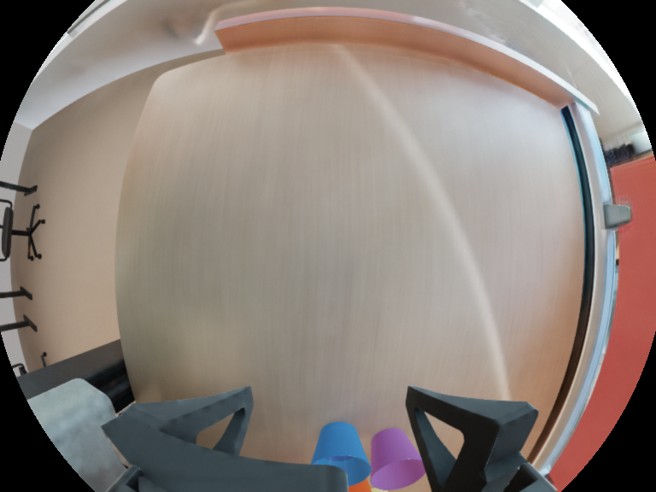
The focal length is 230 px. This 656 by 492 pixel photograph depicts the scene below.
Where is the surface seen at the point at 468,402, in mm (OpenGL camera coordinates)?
(53, -60, -63)

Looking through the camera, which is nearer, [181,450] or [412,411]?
[181,450]

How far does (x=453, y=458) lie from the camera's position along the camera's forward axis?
0.214 feet

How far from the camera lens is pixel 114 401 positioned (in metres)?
0.235

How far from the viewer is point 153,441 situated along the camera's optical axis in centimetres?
3.4

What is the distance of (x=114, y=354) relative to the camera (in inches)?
11.62

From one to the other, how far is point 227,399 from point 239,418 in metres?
0.024

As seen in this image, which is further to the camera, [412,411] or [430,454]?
[412,411]

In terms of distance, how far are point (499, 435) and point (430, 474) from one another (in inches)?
2.17

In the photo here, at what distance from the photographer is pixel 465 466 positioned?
0.045 meters

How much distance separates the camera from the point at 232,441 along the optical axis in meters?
0.078

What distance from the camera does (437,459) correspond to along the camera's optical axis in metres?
0.067

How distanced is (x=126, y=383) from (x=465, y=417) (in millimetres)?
536

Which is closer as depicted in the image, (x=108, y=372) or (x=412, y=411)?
(x=412, y=411)

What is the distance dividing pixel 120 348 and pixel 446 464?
22.78 inches

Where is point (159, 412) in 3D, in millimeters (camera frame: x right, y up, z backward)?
(-53, -52, -46)

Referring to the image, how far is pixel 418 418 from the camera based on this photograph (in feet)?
0.302
